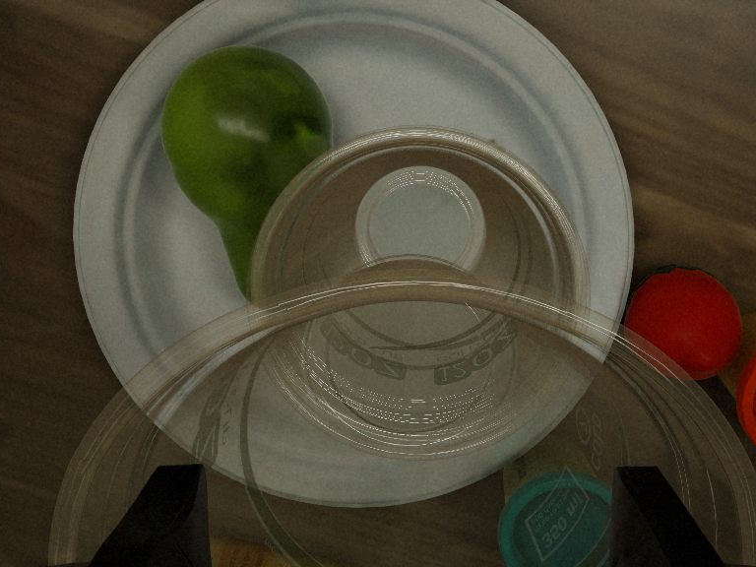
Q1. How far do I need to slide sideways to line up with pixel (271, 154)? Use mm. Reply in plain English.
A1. To line the gripper up with pixel (271, 154), it needs to move 48 mm left.

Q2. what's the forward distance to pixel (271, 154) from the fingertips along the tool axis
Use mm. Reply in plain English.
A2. Moving straight along its axis, the tool tip reaches the level of pixel (271, 154) after 164 mm.

